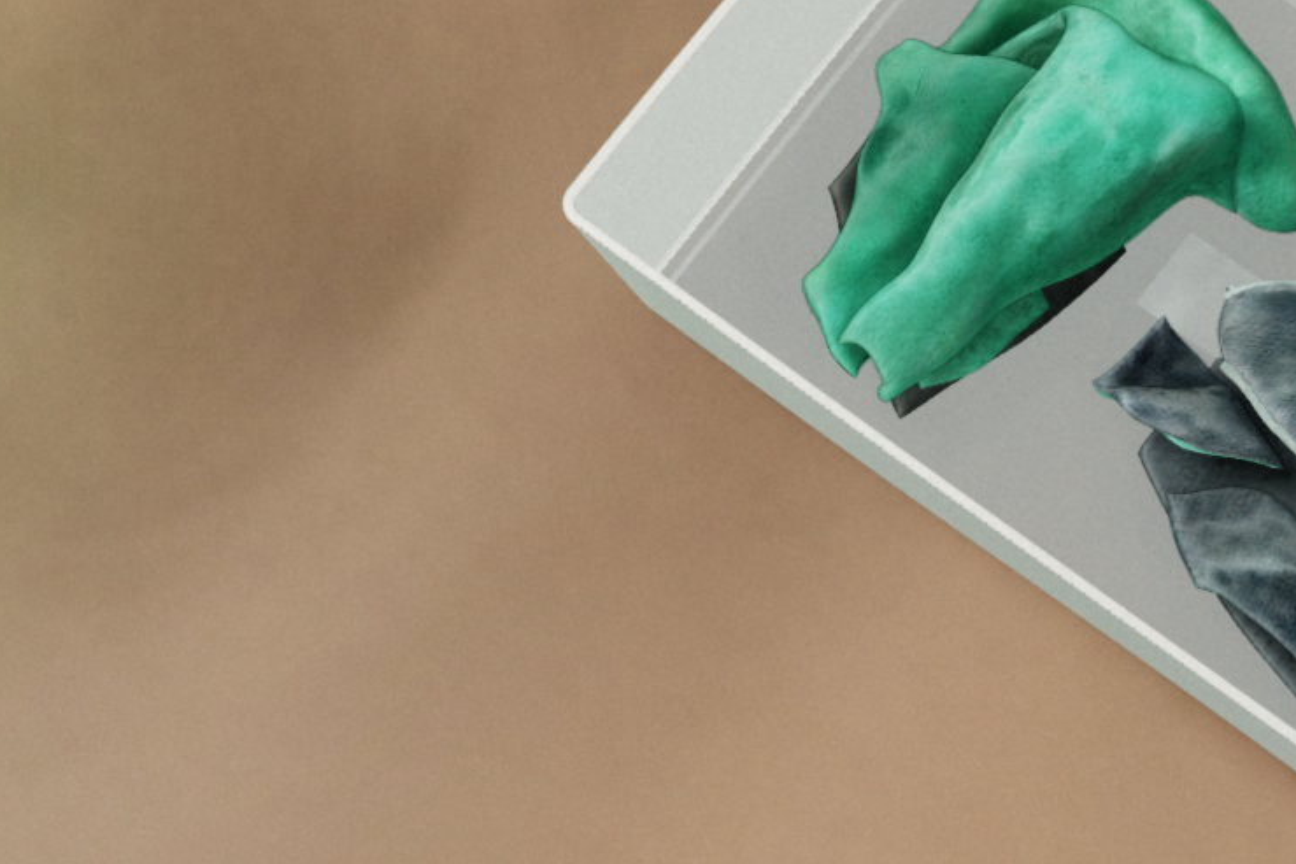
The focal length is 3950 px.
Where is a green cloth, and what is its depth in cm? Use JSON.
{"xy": [1128, 90], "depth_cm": 123.8}
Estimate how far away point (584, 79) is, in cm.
133.8
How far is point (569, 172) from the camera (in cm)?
133.1
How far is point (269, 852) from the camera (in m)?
1.291
